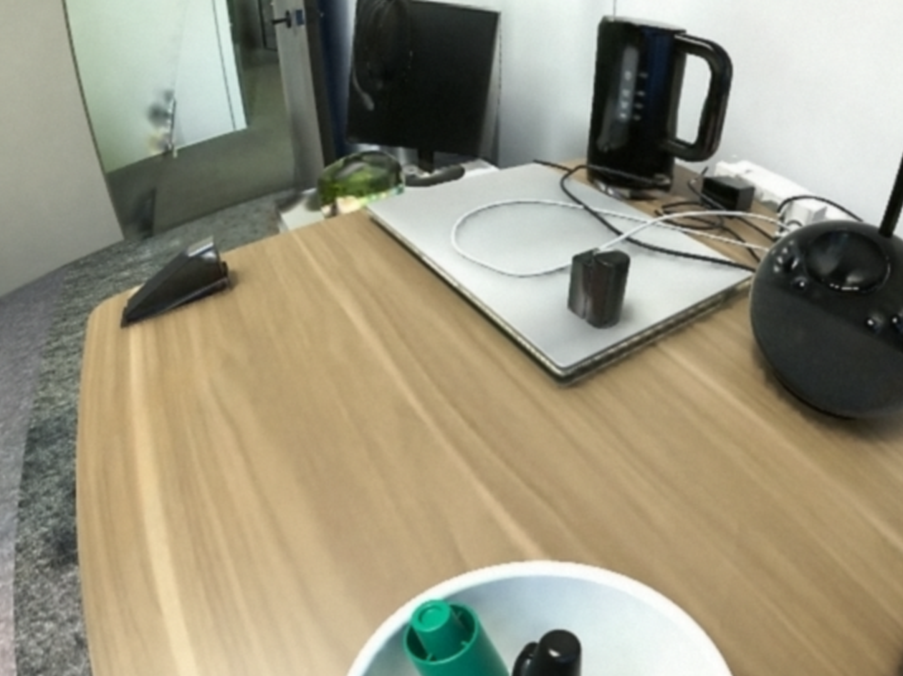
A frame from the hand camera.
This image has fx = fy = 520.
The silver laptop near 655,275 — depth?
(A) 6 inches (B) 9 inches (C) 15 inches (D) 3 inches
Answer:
C
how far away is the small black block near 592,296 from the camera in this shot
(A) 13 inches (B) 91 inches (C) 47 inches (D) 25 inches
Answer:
A
